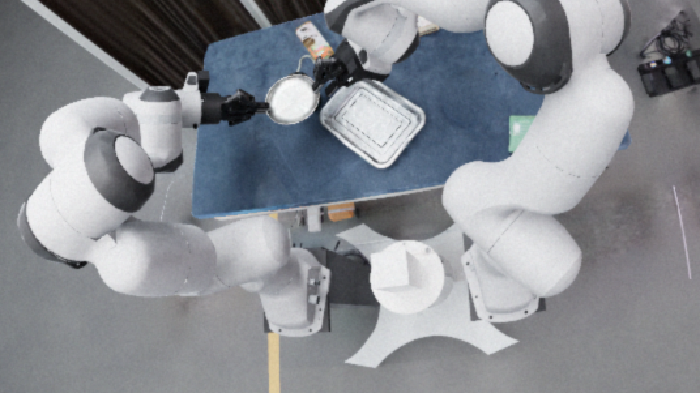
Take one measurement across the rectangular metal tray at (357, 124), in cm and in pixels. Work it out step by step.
Actual size ≈ 19.0 cm
Edges: (348, 147), (394, 91)
Size in pixels = sqrt((394 - 348)^2 + (147 - 91)^2) = 72 px
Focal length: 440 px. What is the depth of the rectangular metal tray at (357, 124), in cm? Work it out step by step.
Distance from the camera = focal length * actual size / size in pixels = 440 * 19.0 / 72 = 116.1 cm
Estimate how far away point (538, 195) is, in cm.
49.2
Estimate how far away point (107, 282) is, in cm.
50.9
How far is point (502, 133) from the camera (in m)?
1.016
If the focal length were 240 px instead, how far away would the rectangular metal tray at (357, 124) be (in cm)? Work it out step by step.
Distance from the camera = focal length * actual size / size in pixels = 240 * 19.0 / 72 = 63.3 cm
